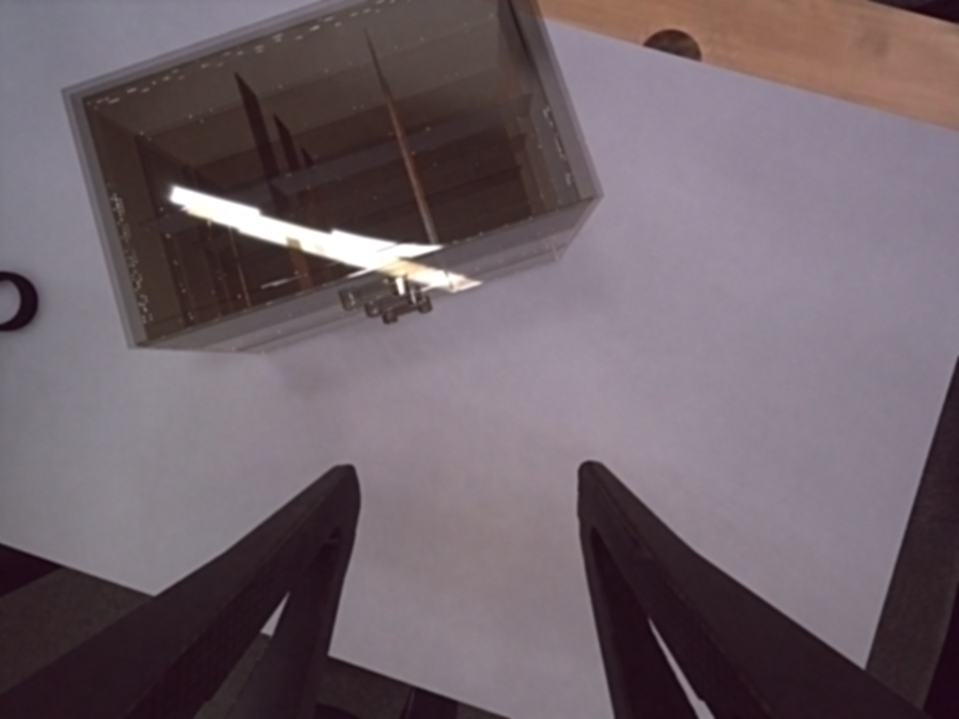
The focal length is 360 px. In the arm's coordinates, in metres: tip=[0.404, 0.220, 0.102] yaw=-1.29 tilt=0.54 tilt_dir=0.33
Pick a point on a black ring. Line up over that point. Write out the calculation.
Black ring: pixel (26, 299)
Spot straight below the gripper: (481, 404)
Gap right in the picture ≈ -0.343 m
Gap up in the picture ≈ 0.077 m
Picture right, in the arm's axes = (cos(yaw), sin(yaw)) = (cos(-1.29), sin(-1.29)) = (0.277, -0.961)
Picture up, in the arm's axes = (-sin(yaw), cos(yaw)) = (0.961, 0.277)
Move = gap right × picture right + gap up × picture up = -0.343 × (0.277, -0.961) + 0.077 × (0.961, 0.277) = (-0.021, 0.351) m
Goal = tip + move = (0.404, 0.220) + (-0.021, 0.351) = (0.383, 0.571) m
Length of the move = √((-0.021)² + 0.351²) = 0.352 m
Lined up to begin with (within 0.02 m)? 0.352 ≥ 0.02, so no
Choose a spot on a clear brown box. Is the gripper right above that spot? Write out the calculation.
Clear brown box: pixel (340, 147)
Spot straight below the gripper: (481, 404)
Gap right in the picture ≈ -0.065 m
Gap up in the picture ≈ 0.132 m
Picture right, in the arm's axes = (cos(yaw), sin(yaw)) = (cos(-1.29), sin(-1.29)) = (0.277, -0.961)
Picture up, in the arm's axes = (-sin(yaw), cos(yaw)) = (0.961, 0.277)
Move = gap right × picture right + gap up × picture up = -0.065 × (0.277, -0.961) + 0.132 × (0.961, 0.277) = (0.109, 0.099) m
Goal = tip + move = (0.404, 0.220) + (0.109, 0.099) = (0.513, 0.319) m
Length of the move = √(0.109² + 0.099²) = 0.147 m
Lined up (within 0.02 m)? 0.147 ≥ 0.02, so no
